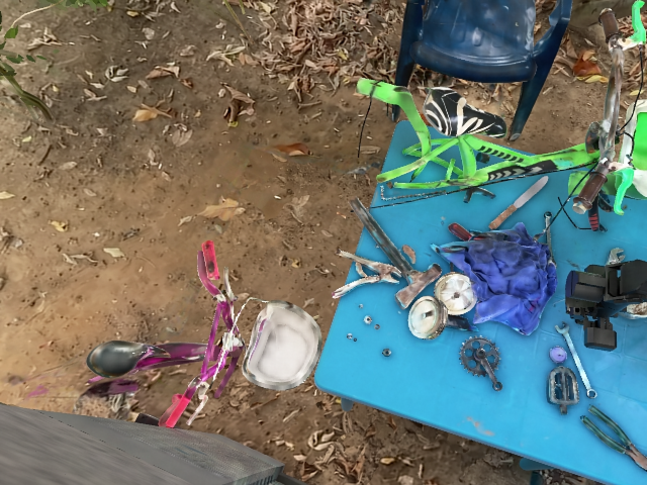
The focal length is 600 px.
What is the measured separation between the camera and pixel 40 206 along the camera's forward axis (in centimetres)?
232.7

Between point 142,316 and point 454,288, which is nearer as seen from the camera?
point 454,288

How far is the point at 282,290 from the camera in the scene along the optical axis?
218.3 centimetres

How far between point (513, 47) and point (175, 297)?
4.844 feet

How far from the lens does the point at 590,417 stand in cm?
132.4

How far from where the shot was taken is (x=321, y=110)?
2.434 meters

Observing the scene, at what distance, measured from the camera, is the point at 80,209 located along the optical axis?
231.9 centimetres

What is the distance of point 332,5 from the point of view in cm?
259.1

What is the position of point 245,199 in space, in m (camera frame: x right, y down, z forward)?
(-0.301, -0.165, 2.310)

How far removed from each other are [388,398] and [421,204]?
1.620ft

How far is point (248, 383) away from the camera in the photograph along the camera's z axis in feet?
6.807

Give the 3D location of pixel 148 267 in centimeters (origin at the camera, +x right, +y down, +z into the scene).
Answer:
(-65.2, 9.2, 223.6)

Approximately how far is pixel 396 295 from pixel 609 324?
0.461m

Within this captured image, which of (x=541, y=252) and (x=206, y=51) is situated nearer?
(x=541, y=252)

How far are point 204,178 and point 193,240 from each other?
0.867 ft

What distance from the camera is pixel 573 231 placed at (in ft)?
4.908
